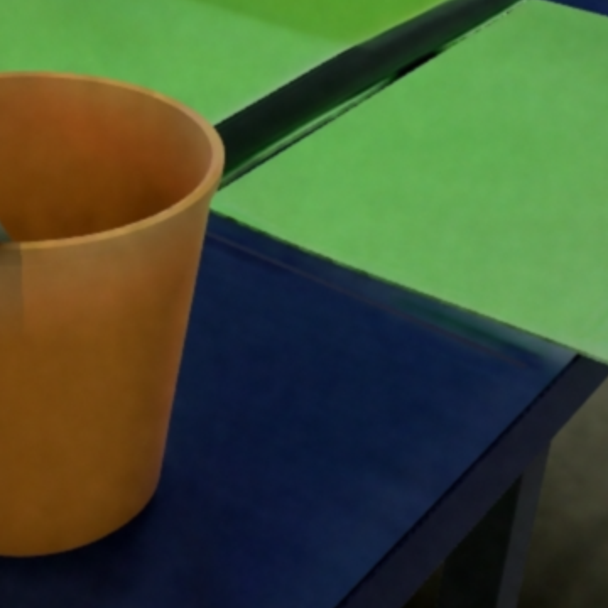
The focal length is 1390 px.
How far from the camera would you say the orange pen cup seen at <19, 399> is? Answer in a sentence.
Measured from the camera, the orange pen cup seen at <19, 399> is 391 mm away.
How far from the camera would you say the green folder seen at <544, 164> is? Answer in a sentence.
Measured from the camera, the green folder seen at <544, 164> is 699 mm away.
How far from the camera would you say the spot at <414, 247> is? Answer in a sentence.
Measured from the camera, the spot at <414, 247> is 618 mm away.
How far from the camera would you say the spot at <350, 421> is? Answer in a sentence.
Measured from the camera, the spot at <350, 421> is 511 mm away.
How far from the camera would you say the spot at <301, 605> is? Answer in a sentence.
Measured from the camera, the spot at <301, 605> is 431 mm away.
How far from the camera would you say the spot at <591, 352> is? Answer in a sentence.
Measured from the camera, the spot at <591, 352> is 558 mm away.
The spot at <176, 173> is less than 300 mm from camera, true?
nope
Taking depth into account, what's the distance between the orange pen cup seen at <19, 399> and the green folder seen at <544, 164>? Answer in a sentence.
The straight-line distance between the orange pen cup seen at <19, 399> and the green folder seen at <544, 164> is 380 mm.
